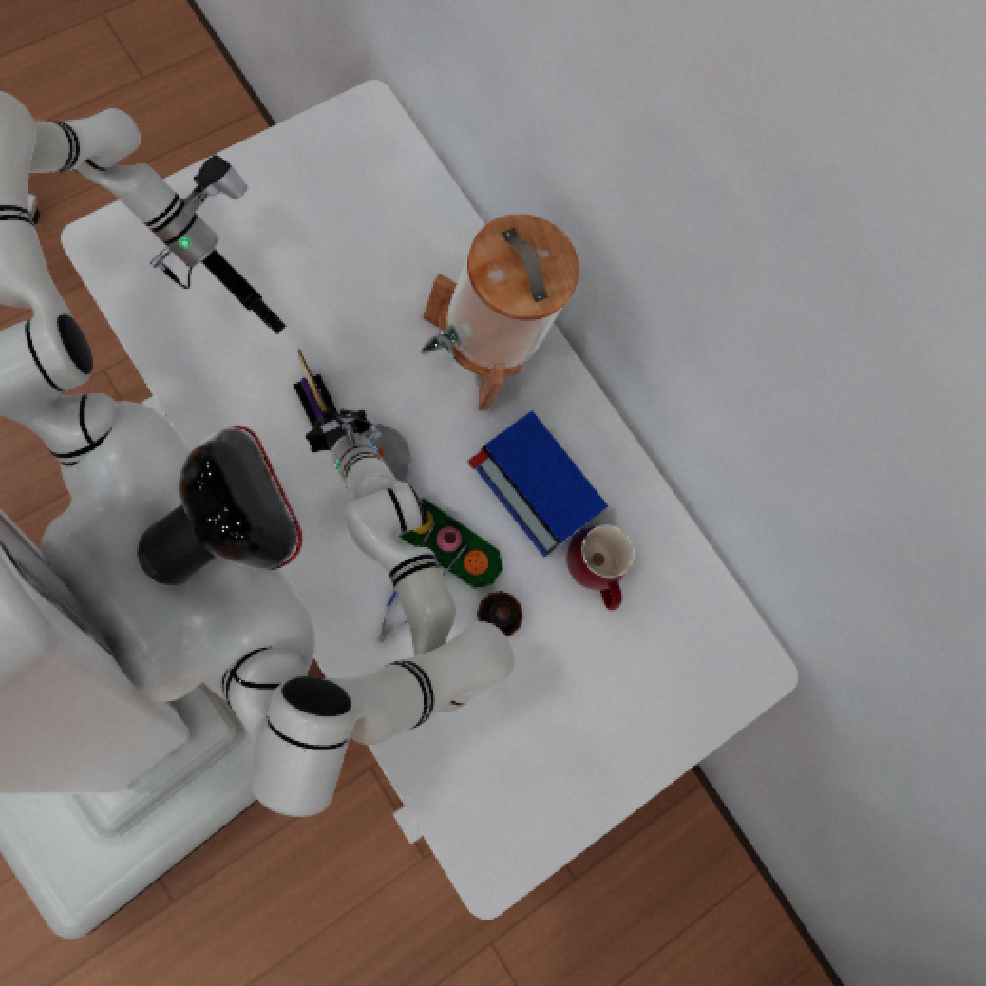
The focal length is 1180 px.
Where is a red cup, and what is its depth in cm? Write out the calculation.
Pixel: (587, 542)
Endpoints: (584, 587), (627, 535)
Size in pixels = sqrt((627 - 584)**2 + (587 - 535)**2) = 67 px
Physical size ~ 9.8 cm
Distance from the camera = focal length * physical size / size in pixels = 1180 * 9.8 / 67 = 172.6 cm
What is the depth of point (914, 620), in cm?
144.6
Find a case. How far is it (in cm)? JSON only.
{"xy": [527, 493], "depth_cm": 169.0}
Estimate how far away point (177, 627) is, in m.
1.184
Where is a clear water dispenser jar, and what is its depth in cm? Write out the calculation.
Pixel: (470, 318)
Endpoints: (448, 308), (533, 353)
Size in pixels = sqrt((533 - 448)**2 + (353 - 308)**2) = 96 px
Physical size ~ 14.0 cm
Distance from the camera = focal length * physical size / size in pixels = 1180 * 14.0 / 96 = 172.1 cm
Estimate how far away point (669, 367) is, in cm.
166.9
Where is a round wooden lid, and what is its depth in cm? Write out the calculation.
Pixel: (532, 266)
Endpoints: (467, 267), (578, 267)
Size in pixels = 578 - 467 = 111 px
Physical size ~ 15.2 cm
Distance from the camera = focal length * physical size / size in pixels = 1180 * 15.2 / 111 = 161.6 cm
